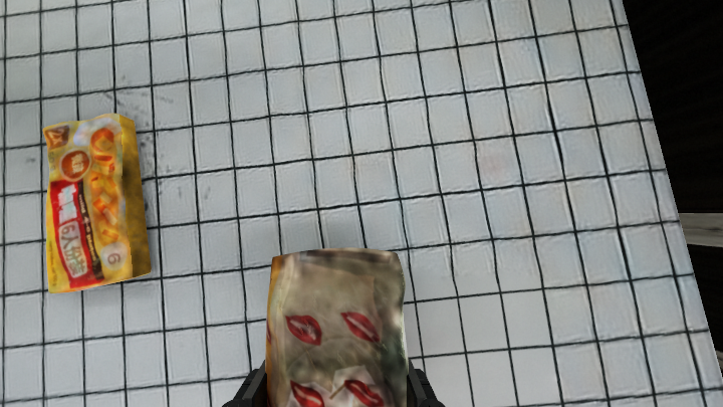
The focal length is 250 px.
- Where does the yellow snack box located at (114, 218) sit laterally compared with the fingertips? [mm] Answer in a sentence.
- Lining my fingers up with the yellow snack box located at (114, 218) takes a sideways move of 195 mm left.
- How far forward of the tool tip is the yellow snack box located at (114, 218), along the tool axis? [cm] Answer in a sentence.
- The gripper's remaining advance to be level with the yellow snack box located at (114, 218) is 3.9 cm.
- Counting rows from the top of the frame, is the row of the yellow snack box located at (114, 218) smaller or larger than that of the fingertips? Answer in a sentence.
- The row number is smaller for the yellow snack box located at (114, 218).
